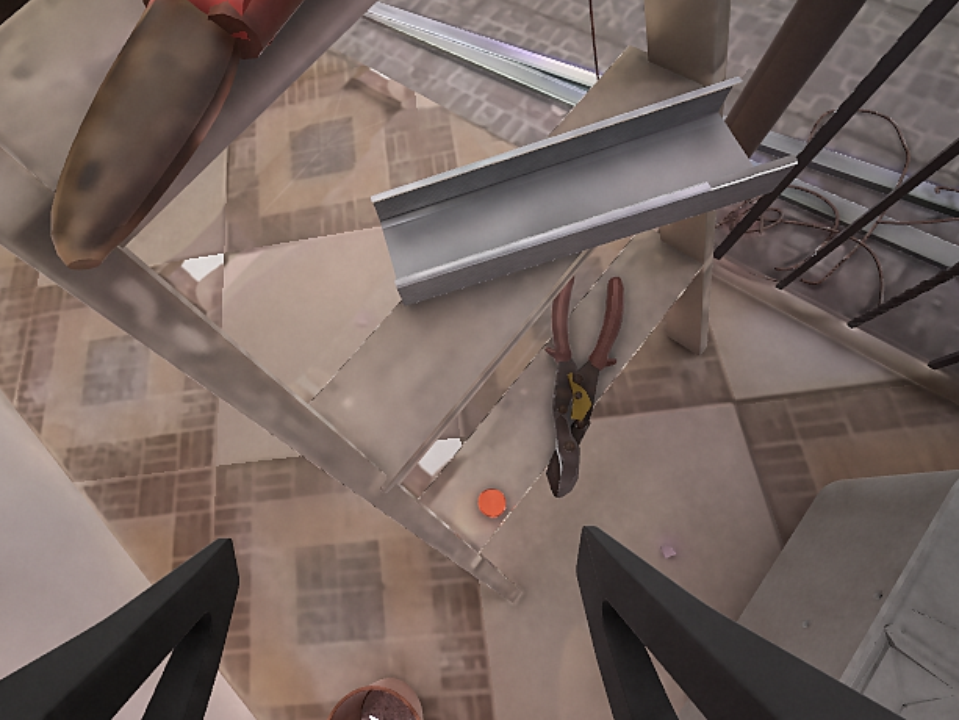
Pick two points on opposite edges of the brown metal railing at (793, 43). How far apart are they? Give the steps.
Actual size ≈ 4.9 cm
Opposite edges: (777, 32), (819, 63)
Size in pixels = √((819 − 777)² + (63 − 32)²) = 52 px
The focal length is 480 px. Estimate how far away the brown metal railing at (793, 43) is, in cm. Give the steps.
Depth = focal length × actual size ÷ size in pixels = 480 × 4.9 ÷ 52 = 45.2 cm
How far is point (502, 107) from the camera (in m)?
0.95
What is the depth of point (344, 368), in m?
0.35
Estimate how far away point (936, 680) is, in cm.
38.4
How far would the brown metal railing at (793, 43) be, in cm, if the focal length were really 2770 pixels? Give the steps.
Depth = focal length × actual size ÷ size in pixels = 2770 × 4.9 ÷ 52 = 261.0 cm
